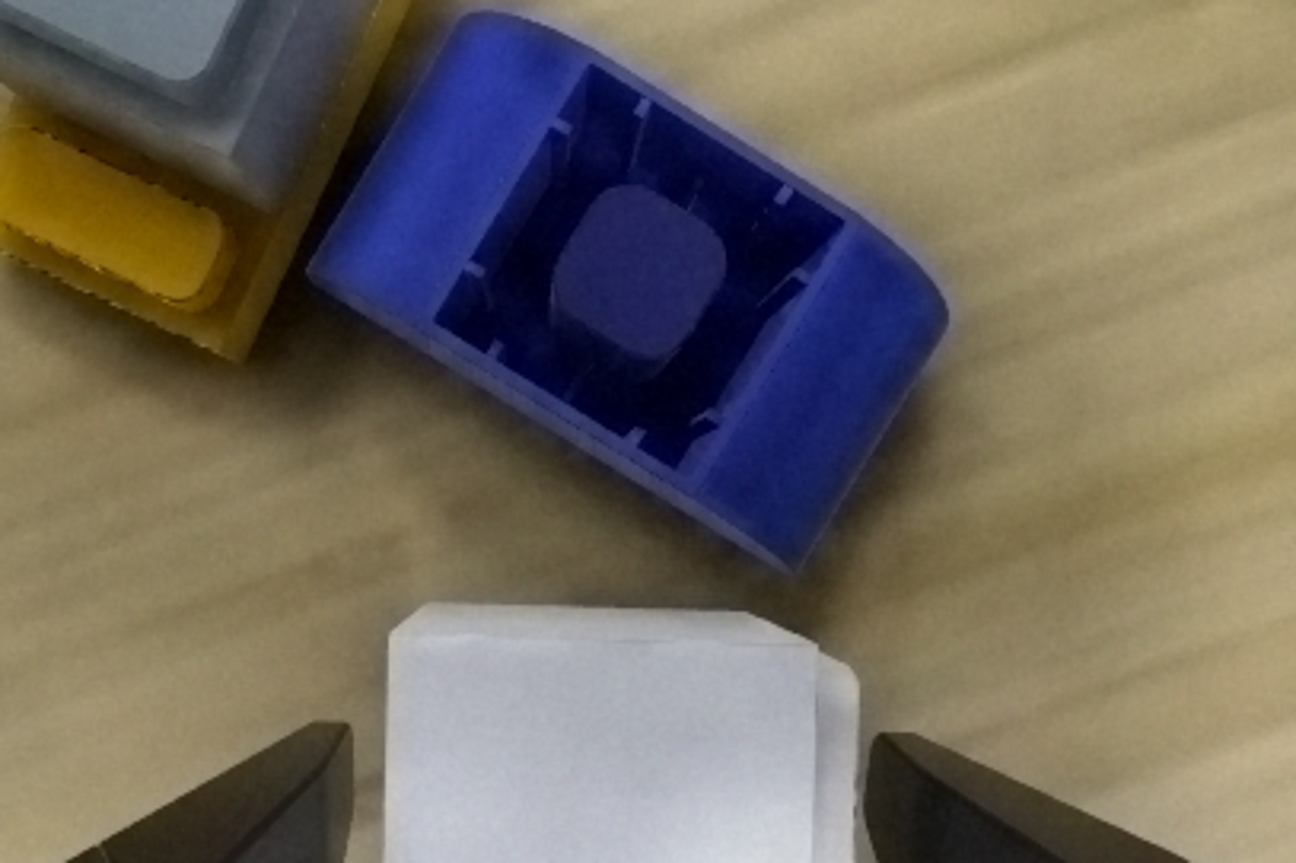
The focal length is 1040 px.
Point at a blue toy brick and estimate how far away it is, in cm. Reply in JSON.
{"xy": [530, 294], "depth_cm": 11.7}
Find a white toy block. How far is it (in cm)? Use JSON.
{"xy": [711, 832], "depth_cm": 9.2}
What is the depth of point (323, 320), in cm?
12.4
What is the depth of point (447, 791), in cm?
9.2
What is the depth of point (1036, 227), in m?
0.12
